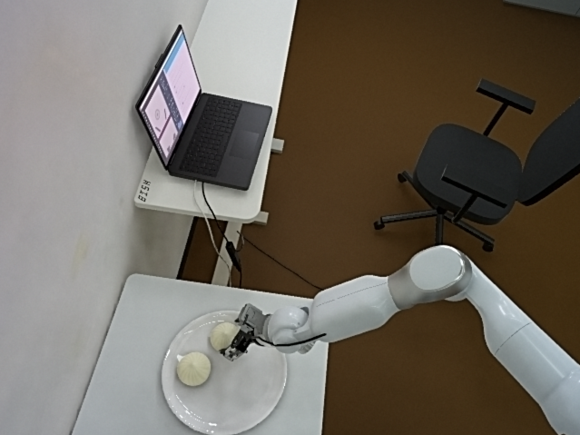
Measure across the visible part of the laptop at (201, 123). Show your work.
True span: about 37.5 cm
Endpoints: (150, 77), (254, 171)
Span in the image = sqrt((254 - 150)^2 + (171 - 77)^2) = 140 px
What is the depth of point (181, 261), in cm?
210.6
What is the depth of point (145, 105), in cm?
116.9
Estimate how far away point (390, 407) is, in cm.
196.3
